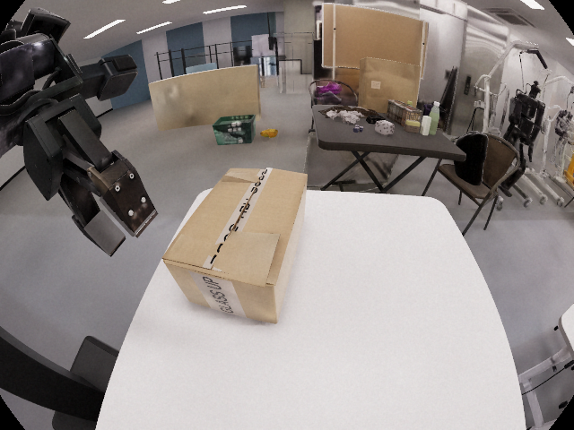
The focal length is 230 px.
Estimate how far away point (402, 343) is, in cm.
25.4
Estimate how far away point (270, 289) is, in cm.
22.7
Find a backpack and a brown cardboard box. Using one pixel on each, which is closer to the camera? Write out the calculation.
Backpack: at (474, 170), depth ≈ 117.5 cm
Brown cardboard box: at (260, 247), depth ≈ 25.3 cm
Comparison: 25.3 < 117.5
Closer to the camera: brown cardboard box
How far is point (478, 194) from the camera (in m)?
1.134
